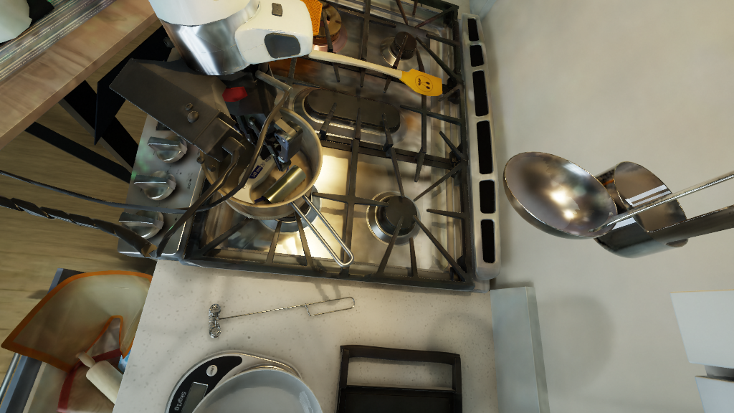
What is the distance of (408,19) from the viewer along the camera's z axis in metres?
0.864

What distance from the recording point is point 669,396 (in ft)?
1.121

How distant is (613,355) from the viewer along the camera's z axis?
404 millimetres

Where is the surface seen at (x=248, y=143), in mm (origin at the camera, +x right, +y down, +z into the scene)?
(-215, -115, 541)

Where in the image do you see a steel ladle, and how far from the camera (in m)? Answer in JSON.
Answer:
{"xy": [560, 183], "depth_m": 0.248}

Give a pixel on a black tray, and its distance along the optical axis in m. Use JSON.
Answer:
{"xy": [381, 395], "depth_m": 0.504}

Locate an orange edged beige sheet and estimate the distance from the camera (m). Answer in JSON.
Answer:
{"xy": [63, 337], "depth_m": 0.892}

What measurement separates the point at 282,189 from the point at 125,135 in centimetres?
70.0

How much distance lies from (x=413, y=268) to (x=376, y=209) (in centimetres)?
15.6

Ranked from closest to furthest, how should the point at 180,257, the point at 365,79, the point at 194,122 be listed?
the point at 194,122 < the point at 180,257 < the point at 365,79

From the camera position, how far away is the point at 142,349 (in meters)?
0.454

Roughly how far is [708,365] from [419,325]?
0.529 metres

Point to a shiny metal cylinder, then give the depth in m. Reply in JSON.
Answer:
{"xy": [272, 192], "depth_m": 0.500}

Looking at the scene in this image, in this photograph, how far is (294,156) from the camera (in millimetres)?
560

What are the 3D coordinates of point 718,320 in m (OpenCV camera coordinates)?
(0.093, 0.030, 0.079)

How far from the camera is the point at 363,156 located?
0.696 meters

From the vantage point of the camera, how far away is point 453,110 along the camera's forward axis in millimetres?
767

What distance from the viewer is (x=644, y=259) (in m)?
0.385

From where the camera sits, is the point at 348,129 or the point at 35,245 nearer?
the point at 348,129

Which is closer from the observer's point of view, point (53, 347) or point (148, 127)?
point (148, 127)

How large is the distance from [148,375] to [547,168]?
59.0 centimetres
